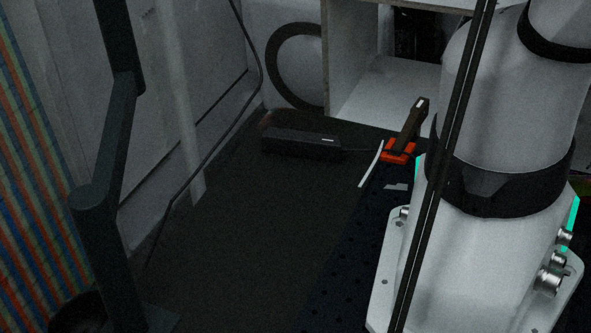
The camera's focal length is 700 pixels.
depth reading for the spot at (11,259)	134.9 centimetres
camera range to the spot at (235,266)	73.9 centimetres
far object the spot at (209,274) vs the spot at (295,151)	The spot at (295,151)
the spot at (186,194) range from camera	204.2 centimetres
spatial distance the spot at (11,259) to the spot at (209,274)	76.9 centimetres
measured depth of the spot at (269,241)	76.4 centimetres
